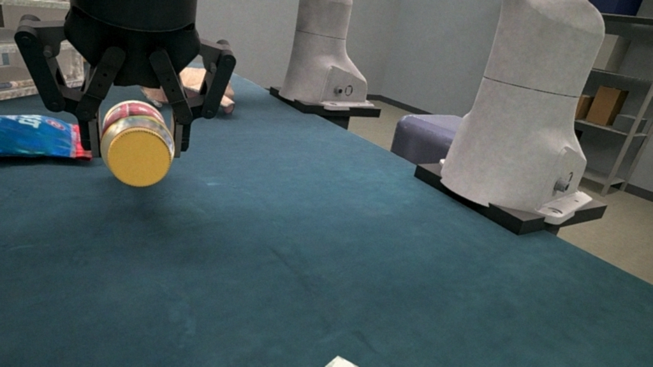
Compute the norm of the vector from the point at [198, 364] to the point at [120, 201]. [cm] Roughly is fine. Digits only. Answer: 20
the depth at the point at [213, 125]? [cm] Roughly is fine. Digits only. Answer: 63
Could you estimate how far the point at [138, 103] is from the camera? [cm] Roughly is fine. Digits only. Answer: 39
Which is nearer to us in this shot, the point at [120, 201] or the point at [198, 364]? Answer: point at [198, 364]
